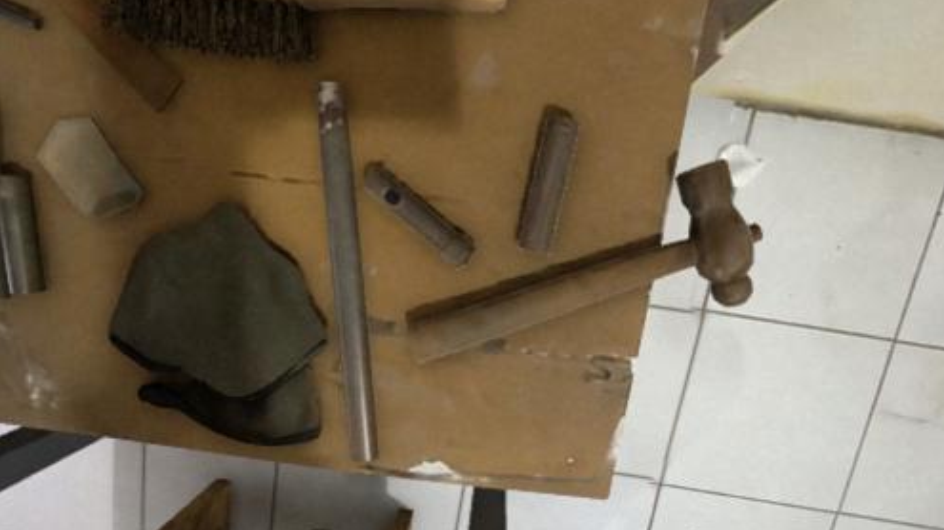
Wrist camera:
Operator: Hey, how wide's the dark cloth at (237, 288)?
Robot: 108 mm
